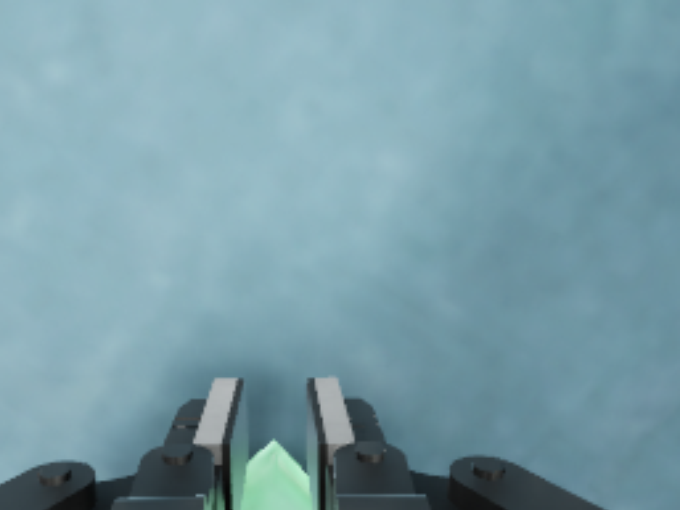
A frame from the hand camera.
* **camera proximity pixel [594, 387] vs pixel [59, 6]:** pixel [59, 6]
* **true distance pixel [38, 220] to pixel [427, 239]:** 9.1 centimeters
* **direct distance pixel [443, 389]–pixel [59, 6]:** 12.5 centimeters
